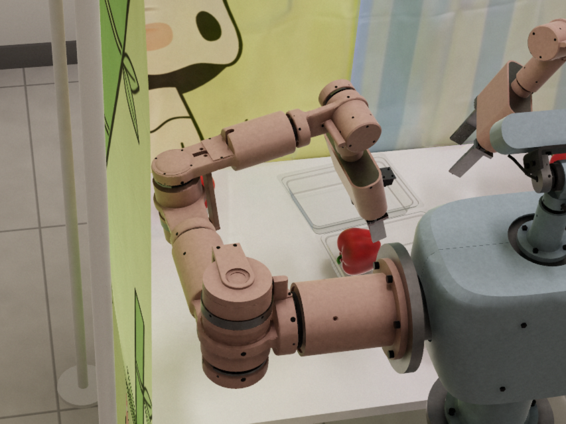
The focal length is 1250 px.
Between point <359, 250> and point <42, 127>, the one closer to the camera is point <359, 250>.
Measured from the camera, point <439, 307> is 1.51m away.
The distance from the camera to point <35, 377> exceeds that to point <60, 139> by 0.57m.
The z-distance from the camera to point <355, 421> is 2.92m.
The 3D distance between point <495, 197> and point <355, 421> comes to 1.42m.
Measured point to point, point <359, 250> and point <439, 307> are 0.67m apart.
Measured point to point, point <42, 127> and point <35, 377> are 0.90m apart.
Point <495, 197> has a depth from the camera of 1.60m.
